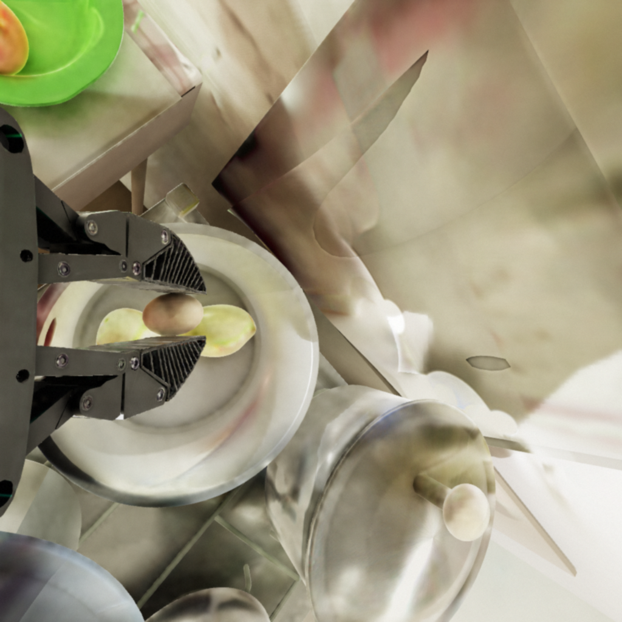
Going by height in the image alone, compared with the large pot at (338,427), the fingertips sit higher.
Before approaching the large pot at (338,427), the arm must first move 86 mm right and 106 mm down.
